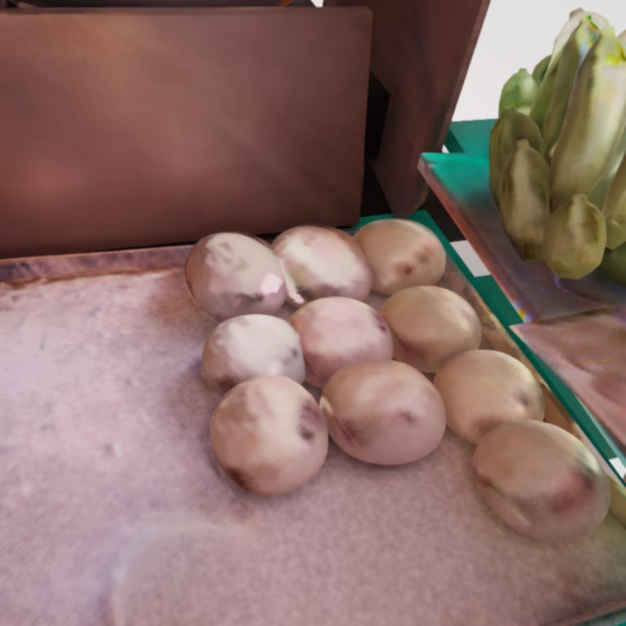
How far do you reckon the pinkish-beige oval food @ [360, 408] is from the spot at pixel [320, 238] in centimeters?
about 17.1cm
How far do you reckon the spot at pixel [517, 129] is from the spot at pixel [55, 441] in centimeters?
about 35.4cm
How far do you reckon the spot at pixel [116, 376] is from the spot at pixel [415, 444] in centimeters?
about 20.3cm
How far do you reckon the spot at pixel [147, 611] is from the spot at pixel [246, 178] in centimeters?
about 34.2cm
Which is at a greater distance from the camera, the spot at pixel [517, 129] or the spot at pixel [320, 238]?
the spot at pixel [320, 238]
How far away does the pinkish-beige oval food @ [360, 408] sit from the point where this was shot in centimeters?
about 36.9cm
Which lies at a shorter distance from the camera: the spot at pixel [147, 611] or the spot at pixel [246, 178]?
the spot at pixel [147, 611]
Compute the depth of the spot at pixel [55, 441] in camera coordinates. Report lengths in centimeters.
about 37.7cm
